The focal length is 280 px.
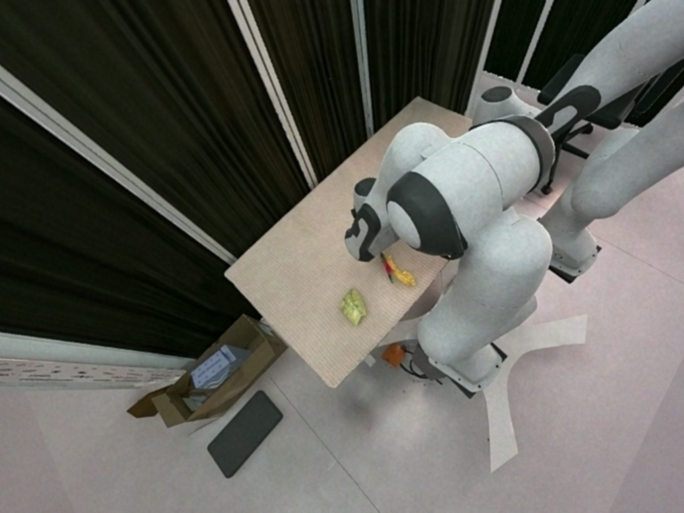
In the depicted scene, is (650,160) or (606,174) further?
(606,174)

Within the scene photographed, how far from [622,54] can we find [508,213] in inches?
16.58

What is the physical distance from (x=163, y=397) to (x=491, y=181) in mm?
1670

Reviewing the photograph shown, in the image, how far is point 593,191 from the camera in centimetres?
58.1

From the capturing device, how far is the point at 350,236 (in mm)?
679

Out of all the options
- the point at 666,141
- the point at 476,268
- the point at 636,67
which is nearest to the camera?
the point at 476,268

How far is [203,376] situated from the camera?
1.451 m

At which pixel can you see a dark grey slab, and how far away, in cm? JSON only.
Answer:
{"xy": [227, 453], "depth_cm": 147.3}

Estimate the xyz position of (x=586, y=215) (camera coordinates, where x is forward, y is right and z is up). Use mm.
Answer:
(621, 588, 96)

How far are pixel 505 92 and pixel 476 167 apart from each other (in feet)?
1.799

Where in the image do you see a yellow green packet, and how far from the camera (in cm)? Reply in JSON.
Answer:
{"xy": [356, 306], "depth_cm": 94.4}

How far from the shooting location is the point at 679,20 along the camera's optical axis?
373mm

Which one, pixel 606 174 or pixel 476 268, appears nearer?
pixel 476 268

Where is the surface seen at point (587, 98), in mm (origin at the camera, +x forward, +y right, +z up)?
(488, 464, 295)

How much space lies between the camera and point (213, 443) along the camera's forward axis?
1507mm

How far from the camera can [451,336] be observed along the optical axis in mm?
493

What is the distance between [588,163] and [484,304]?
1.854 feet

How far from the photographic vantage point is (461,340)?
1.594 feet

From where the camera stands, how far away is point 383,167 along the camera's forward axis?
44.1 cm

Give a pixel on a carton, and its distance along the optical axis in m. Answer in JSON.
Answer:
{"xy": [263, 355], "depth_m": 1.416}
